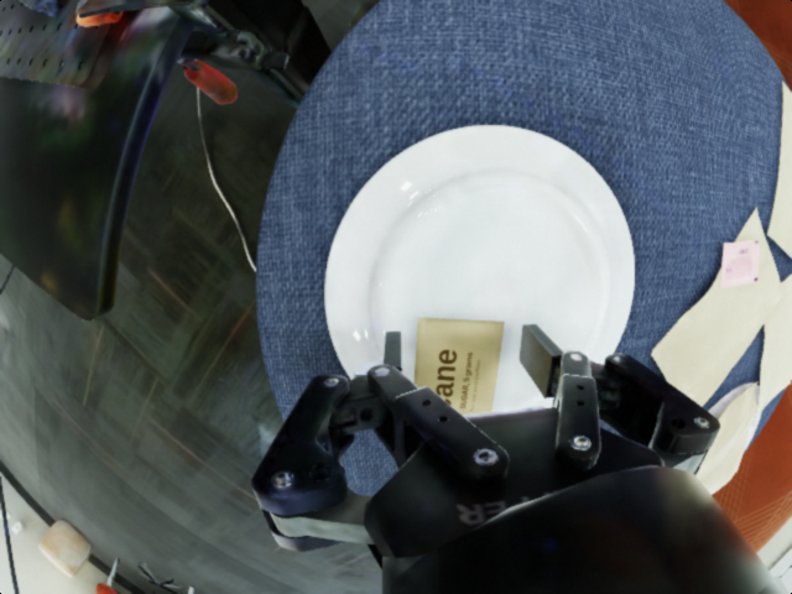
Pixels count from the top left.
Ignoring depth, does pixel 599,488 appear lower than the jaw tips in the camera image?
yes
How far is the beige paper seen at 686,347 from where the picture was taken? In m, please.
0.192
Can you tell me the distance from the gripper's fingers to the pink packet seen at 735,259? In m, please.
0.234
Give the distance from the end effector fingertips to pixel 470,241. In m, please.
0.052
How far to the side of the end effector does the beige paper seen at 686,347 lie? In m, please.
0.188 to the right
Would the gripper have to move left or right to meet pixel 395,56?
left
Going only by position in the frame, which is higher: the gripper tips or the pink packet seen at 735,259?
the pink packet seen at 735,259
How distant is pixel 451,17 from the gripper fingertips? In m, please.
0.179
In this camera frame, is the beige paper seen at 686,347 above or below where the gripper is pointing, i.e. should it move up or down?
down
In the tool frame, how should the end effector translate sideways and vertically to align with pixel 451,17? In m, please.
0.004 to the left and 0.177 up
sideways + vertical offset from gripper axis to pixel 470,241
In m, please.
0.003 to the right and 0.051 up
